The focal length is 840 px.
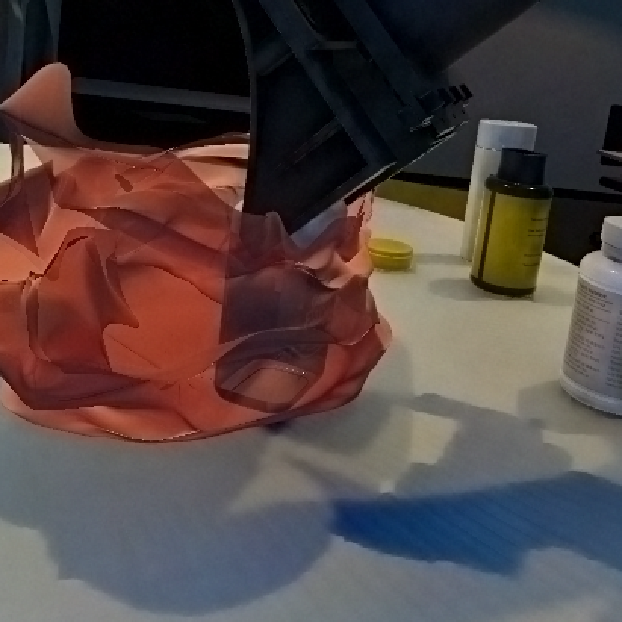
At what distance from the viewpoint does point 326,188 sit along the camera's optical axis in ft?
1.081

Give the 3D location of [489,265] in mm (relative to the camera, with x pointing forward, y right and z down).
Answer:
(620, 130, -36)

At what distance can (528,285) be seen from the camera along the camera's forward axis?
24.54 inches

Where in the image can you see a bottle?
(494, 261)

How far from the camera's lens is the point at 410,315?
561 millimetres

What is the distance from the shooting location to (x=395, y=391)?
1.463ft

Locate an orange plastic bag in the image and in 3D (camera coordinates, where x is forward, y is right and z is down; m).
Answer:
(105, 265), at (0.283, -0.069, -0.016)

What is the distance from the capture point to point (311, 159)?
0.328 m

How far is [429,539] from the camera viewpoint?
327 mm

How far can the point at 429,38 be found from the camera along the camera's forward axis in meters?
0.317

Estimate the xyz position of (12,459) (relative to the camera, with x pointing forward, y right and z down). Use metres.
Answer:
(0.340, -0.116, 0.055)

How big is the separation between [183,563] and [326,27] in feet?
0.654

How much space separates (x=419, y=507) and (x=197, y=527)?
88 mm

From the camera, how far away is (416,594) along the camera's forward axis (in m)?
0.298

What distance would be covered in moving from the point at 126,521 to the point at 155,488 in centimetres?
2.4
